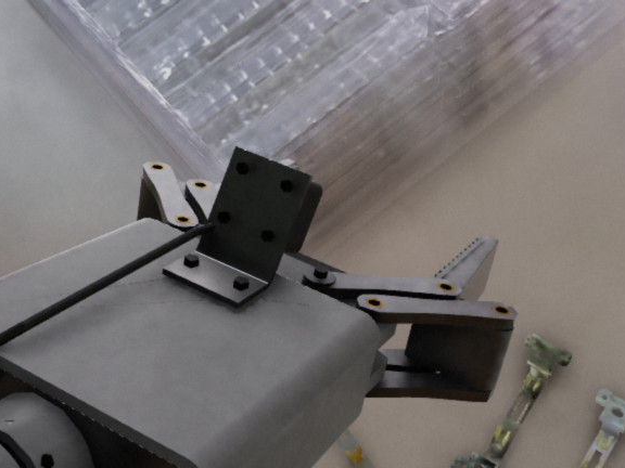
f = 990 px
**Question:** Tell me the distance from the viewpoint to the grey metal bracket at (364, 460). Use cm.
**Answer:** 63.8 centimetres

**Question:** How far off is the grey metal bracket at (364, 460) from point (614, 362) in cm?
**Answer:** 17.3 centimetres

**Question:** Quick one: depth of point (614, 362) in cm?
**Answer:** 63.6 centimetres

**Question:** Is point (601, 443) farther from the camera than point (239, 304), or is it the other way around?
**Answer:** Point (601, 443)

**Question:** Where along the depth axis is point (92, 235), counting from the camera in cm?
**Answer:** 76.3 centimetres

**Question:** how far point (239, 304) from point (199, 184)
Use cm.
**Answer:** 9.9 centimetres

